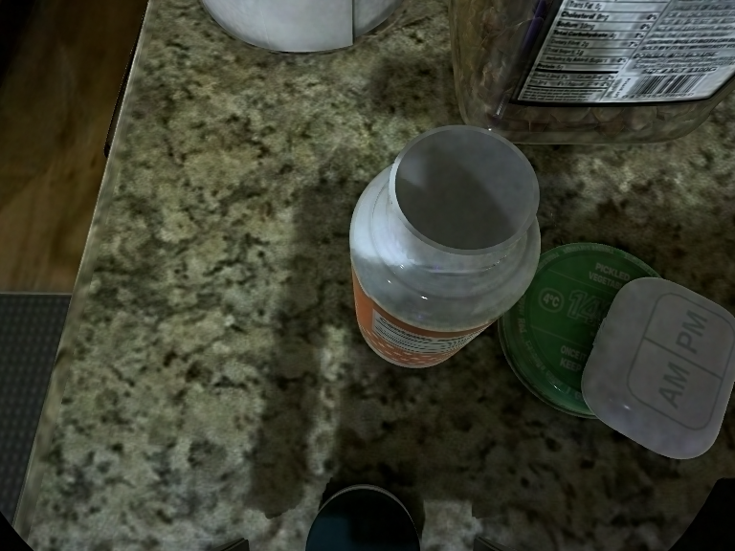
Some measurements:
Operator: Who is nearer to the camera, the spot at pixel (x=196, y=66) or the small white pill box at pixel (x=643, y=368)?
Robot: The small white pill box at pixel (x=643, y=368)
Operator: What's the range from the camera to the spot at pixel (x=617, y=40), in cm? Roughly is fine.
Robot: 15 centimetres
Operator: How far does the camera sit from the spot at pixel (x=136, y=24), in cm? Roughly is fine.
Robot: 155 centimetres
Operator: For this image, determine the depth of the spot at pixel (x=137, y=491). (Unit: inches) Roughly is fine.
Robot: 6 inches
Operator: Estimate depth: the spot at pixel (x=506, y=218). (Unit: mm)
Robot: 105 millimetres
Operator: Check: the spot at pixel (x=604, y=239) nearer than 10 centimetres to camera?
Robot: No
